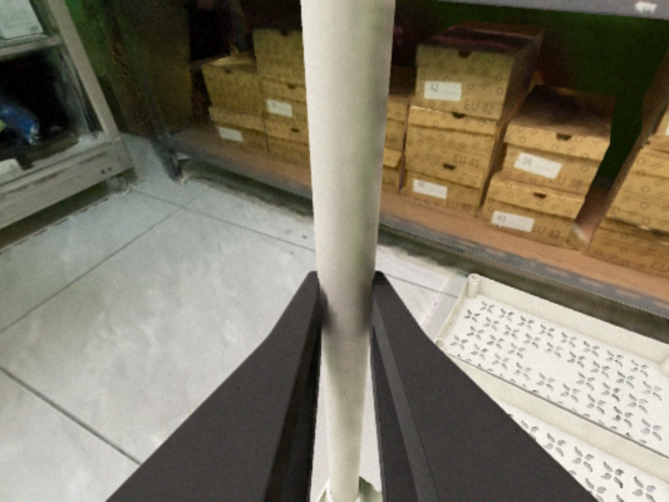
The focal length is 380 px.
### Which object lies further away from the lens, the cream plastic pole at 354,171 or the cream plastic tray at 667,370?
cream plastic tray

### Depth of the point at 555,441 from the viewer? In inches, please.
20.6

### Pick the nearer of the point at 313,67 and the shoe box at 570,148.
point at 313,67

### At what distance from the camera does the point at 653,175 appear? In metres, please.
0.531

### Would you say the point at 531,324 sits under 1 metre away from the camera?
yes

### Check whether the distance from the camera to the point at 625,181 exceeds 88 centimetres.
no

